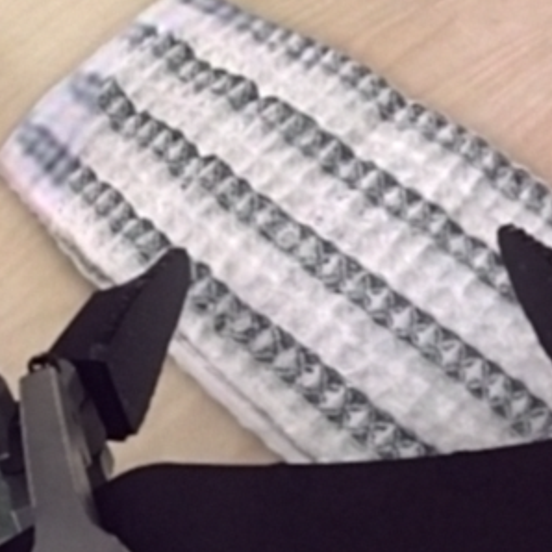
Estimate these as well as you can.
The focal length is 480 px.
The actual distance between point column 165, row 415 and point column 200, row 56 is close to 15.1 cm.
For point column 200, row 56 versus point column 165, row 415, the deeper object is point column 200, row 56.
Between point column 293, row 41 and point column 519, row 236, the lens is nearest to point column 519, row 236.
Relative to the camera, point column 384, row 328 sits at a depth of 15.9 cm.
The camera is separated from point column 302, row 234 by 17.1 cm.
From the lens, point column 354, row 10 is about 20.6 cm away.
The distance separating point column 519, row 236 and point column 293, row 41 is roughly 13.8 cm.
